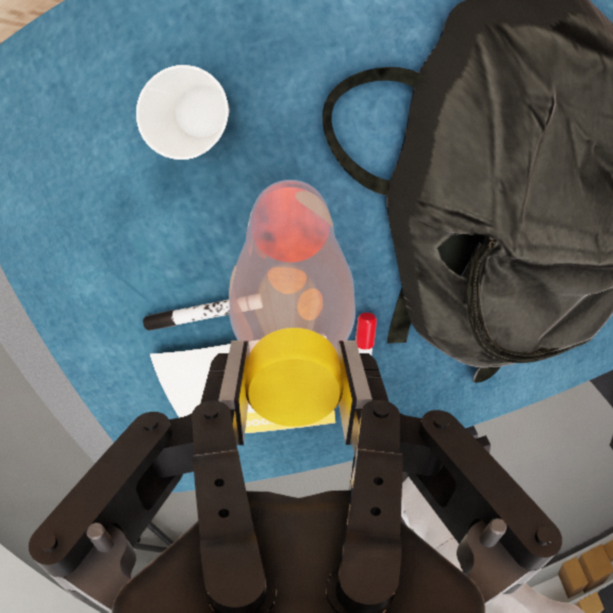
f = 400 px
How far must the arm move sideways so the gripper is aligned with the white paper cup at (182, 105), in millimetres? left 102 millimetres
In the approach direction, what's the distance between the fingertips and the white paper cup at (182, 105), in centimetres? 26.7 centimetres
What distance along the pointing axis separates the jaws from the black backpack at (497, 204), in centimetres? 21.5 centimetres
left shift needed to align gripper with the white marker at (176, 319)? yep
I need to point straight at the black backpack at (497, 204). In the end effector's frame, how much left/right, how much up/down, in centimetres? right 19.9 centimetres, then up 1.9 centimetres
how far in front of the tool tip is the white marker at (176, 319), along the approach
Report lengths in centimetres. 25.0 centimetres
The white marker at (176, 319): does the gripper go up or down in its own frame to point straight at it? down
